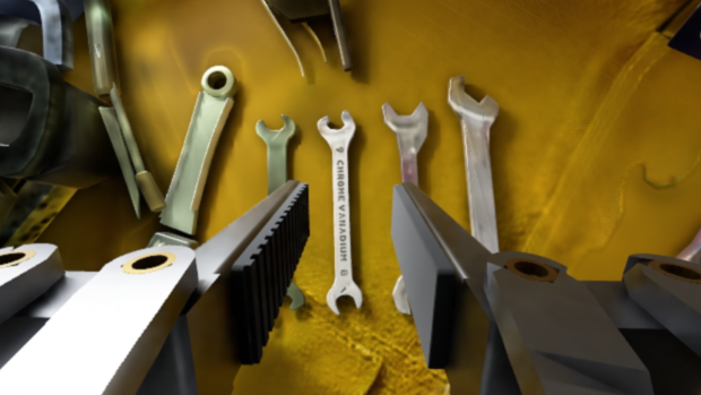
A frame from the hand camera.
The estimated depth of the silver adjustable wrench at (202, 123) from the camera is 18cm.
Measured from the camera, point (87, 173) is 17cm away.
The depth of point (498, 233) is 18cm.
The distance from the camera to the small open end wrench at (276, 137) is 18cm.
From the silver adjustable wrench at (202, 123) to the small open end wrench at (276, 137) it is 5cm.
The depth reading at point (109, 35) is 18cm.
